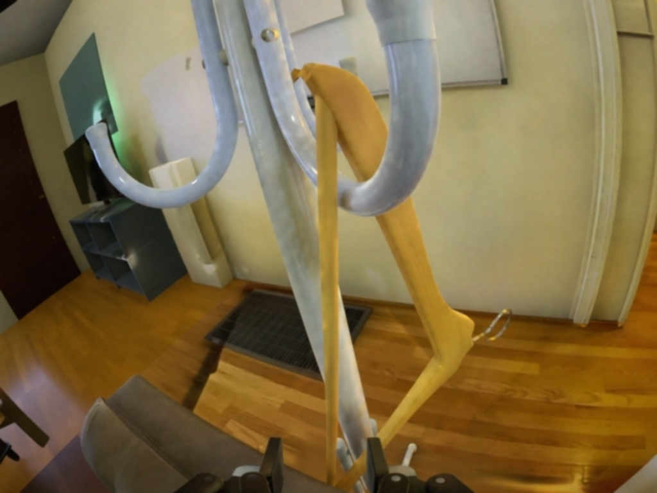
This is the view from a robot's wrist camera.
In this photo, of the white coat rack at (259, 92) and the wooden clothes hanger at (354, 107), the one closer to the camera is the wooden clothes hanger.
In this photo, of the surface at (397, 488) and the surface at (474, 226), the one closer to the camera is the surface at (397, 488).
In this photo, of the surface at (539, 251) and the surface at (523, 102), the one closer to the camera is the surface at (523, 102).
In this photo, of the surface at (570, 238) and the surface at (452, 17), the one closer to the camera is the surface at (452, 17).
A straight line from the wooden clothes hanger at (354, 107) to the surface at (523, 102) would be 1026 mm long.
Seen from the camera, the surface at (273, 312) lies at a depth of 1636 mm.
